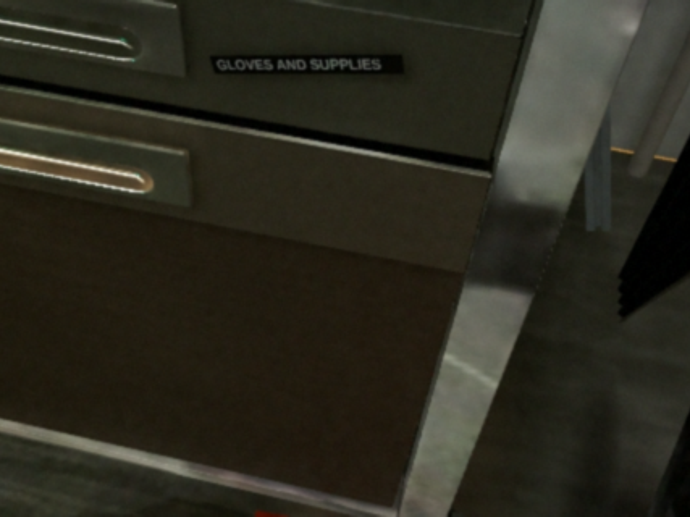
1. What's the range from the camera to the surface at [550, 490]?
1123 millimeters
2. How far away from the viewer does the surface at [367, 275] sit?
610 millimeters
3. How far from the camera would you say the surface at [669, 403] is?
1219 millimeters
4. So how far away from us is the surface at [254, 223] in this picture?
576 millimeters
